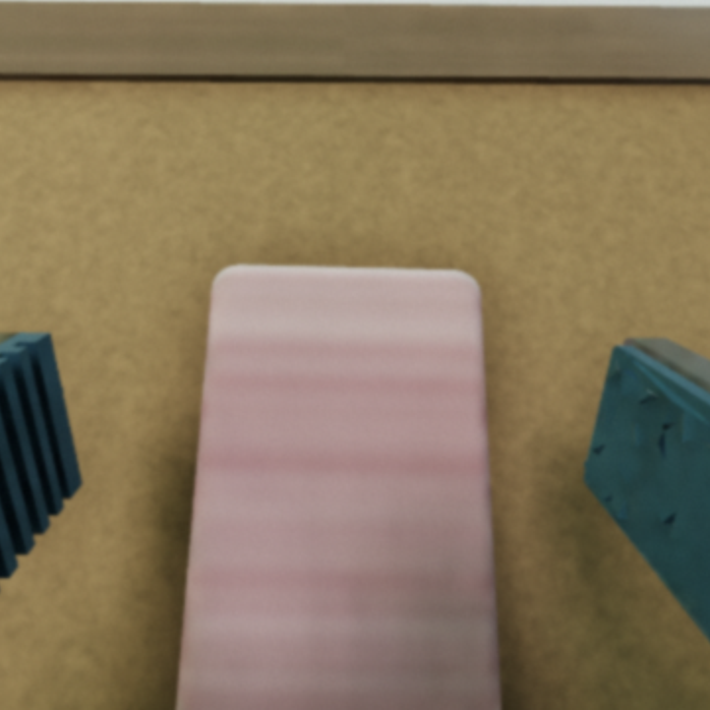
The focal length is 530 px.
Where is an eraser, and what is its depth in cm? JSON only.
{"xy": [303, 410], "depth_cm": 9.6}
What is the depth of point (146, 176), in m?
0.137
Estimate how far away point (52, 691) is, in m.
0.108
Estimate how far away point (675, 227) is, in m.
0.136
